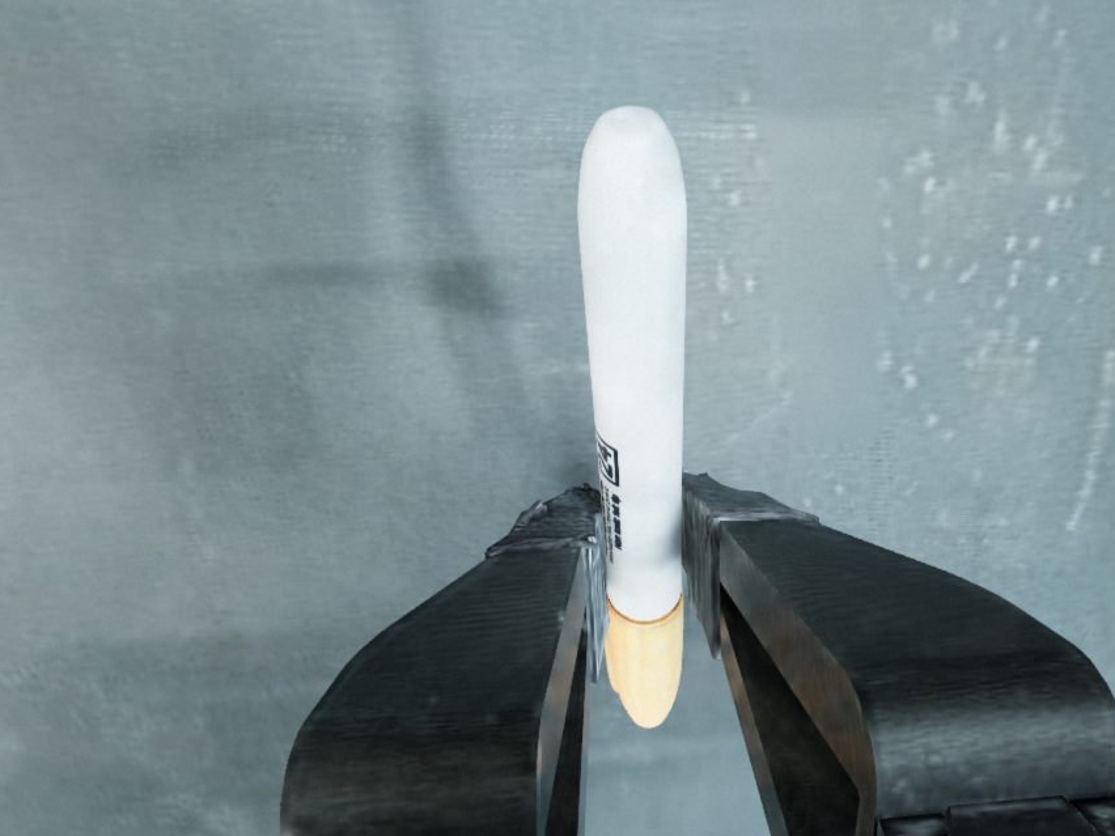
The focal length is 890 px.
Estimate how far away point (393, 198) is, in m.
0.17
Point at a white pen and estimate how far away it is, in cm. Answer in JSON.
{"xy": [630, 332], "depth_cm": 9.6}
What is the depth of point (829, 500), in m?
0.20
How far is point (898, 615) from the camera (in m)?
0.08
